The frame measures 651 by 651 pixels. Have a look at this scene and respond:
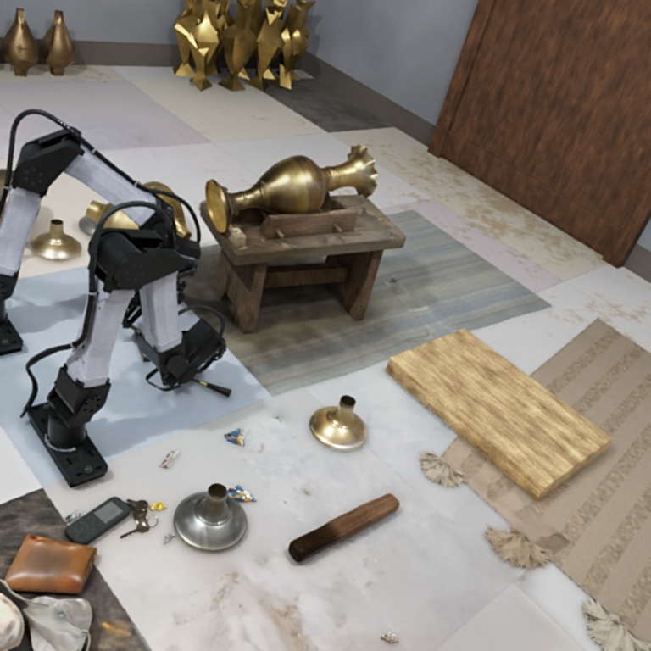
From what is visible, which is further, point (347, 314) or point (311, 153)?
point (311, 153)

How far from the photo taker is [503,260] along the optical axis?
2.400 meters

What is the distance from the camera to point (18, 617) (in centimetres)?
97.7

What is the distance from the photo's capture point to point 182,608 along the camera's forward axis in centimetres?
109.7

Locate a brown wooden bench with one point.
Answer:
(240,269)

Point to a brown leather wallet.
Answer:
(75,564)

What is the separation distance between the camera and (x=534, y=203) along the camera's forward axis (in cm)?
278.2

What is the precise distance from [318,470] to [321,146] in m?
1.769

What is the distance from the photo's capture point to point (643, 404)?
73.97 inches

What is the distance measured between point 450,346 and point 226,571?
2.829ft

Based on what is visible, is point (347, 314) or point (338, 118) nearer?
point (347, 314)

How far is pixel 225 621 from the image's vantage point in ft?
3.597

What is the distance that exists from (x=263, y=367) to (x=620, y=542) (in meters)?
0.834

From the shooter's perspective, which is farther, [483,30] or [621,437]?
[483,30]

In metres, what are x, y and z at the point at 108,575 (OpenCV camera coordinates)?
(-0.340, 0.391, 1.111)

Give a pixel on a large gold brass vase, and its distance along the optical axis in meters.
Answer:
(284, 191), 1.571 meters

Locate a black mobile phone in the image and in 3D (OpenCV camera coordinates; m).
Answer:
[98,525], at (-0.371, 0.326, 1.163)

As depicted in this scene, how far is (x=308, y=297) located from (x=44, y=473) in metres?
0.872

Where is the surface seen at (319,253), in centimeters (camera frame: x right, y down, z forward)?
(-1.5, -16.6, 164.8)

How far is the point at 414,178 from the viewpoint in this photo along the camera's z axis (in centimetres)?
282.0

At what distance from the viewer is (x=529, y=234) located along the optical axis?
8.665 ft
